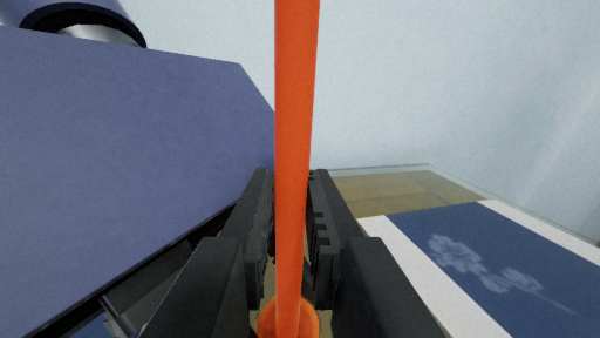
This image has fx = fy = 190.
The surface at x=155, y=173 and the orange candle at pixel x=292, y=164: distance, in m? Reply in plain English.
Roughly 0.049 m in a straight line.
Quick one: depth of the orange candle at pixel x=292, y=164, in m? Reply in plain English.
Looks like 0.056 m.
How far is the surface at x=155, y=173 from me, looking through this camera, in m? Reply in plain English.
Roughly 0.067 m.
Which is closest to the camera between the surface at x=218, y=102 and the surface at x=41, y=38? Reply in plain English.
Going with the surface at x=41, y=38.
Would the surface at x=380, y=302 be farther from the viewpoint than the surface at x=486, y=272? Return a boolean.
False
